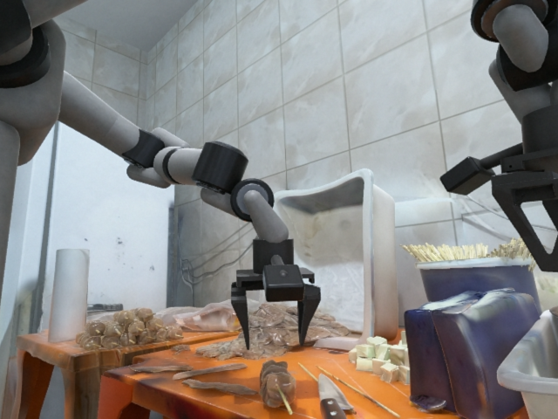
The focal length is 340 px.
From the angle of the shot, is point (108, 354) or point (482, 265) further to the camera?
point (108, 354)

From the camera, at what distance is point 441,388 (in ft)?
1.300

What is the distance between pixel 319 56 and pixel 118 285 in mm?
1298

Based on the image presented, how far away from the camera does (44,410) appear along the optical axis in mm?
1244

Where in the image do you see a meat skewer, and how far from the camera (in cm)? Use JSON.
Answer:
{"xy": [274, 374], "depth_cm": 44.0}

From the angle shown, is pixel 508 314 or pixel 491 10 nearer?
pixel 491 10

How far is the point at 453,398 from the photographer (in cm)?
38.4

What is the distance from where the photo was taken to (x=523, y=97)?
324mm

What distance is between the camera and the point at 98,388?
0.787 m

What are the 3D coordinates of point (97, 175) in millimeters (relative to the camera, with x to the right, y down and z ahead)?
(-808, -153, 1501)

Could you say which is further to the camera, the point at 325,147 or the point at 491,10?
the point at 325,147

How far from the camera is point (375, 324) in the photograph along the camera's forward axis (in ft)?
2.364

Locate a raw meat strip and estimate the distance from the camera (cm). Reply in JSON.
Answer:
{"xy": [223, 386], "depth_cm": 49.6}

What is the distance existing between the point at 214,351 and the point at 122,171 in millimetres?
1153

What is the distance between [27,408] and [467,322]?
1390 millimetres

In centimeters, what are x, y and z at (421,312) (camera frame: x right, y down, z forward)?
(17.5, 12.6, 41.6)

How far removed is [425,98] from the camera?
1.045 m

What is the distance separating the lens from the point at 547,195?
275mm

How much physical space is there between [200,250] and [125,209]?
443 mm

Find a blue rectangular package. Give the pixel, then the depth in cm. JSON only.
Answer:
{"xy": [438, 382], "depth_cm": 40.0}

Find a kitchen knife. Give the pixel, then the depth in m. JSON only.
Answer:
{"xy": [333, 410], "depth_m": 0.363}
